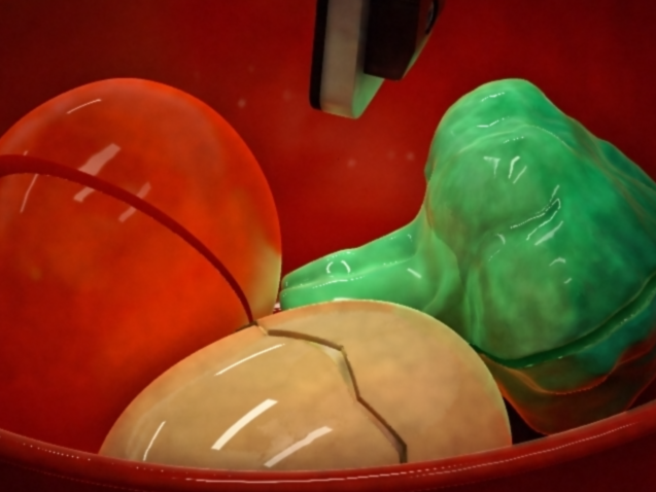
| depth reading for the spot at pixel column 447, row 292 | 21.6 inches. |
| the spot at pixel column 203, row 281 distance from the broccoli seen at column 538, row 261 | 1.9 inches. |
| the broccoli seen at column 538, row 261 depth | 21.2 inches. |
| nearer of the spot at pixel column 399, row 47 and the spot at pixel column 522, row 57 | The spot at pixel column 399, row 47. |
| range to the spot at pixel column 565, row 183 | 21.4 inches. |
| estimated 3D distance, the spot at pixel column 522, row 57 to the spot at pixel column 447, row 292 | 2.6 inches. |
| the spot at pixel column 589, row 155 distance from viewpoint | 21.8 inches. |
